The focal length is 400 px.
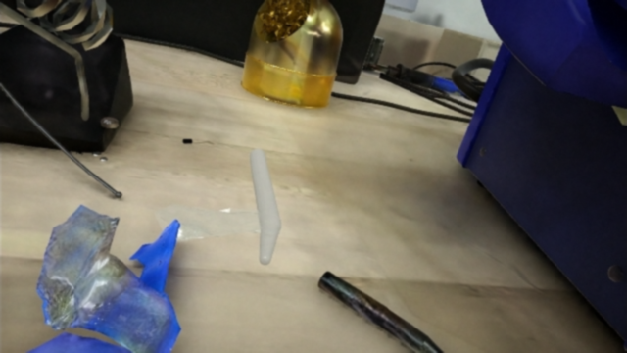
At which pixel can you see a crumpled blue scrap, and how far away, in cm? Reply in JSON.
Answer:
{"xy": [108, 295], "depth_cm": 7.4}

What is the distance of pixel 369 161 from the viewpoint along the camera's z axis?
8.54 inches

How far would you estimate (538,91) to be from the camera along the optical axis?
0.176 meters

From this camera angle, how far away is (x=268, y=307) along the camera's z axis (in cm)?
10.2

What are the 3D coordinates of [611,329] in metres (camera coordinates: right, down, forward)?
(0.095, 0.049, 0.128)

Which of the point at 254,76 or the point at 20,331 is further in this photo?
the point at 254,76

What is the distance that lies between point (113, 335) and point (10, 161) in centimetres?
9.6

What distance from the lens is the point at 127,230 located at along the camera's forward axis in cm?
11.6

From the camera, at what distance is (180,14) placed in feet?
1.150

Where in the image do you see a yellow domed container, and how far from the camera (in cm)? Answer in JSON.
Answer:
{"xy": [282, 63], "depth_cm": 26.7}

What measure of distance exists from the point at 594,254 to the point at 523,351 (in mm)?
45

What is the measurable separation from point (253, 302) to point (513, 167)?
0.138 meters

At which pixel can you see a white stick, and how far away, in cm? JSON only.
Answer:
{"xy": [259, 177], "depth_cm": 15.1}

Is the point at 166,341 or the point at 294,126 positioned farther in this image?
the point at 294,126

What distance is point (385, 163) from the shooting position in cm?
22.0

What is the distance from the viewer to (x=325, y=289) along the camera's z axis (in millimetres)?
109

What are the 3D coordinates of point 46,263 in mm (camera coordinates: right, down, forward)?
(-49, 16, 75)

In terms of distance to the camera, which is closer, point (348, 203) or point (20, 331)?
point (20, 331)

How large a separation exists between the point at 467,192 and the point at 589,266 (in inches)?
3.20

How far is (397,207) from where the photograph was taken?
0.567ft
